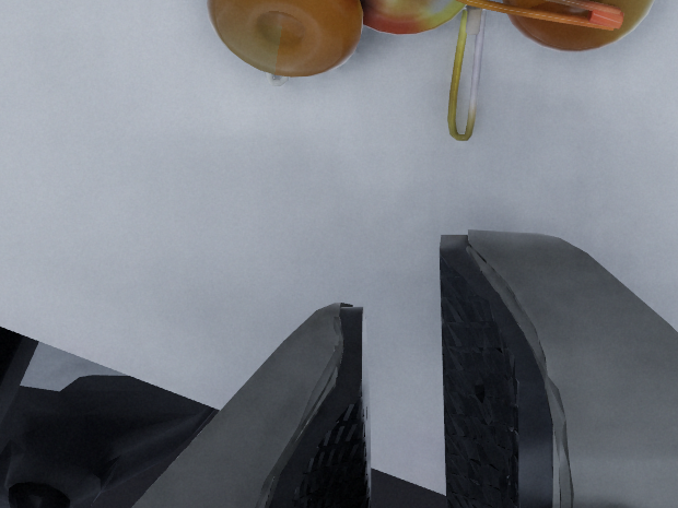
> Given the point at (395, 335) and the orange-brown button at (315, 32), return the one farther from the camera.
The point at (395, 335) is further.
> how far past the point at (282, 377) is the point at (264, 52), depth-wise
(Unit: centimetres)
The gap is 3.3cm.
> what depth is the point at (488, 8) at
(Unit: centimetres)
Looks like 14.0cm.
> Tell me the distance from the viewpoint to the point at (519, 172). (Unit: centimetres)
Estimated at 16.8cm.
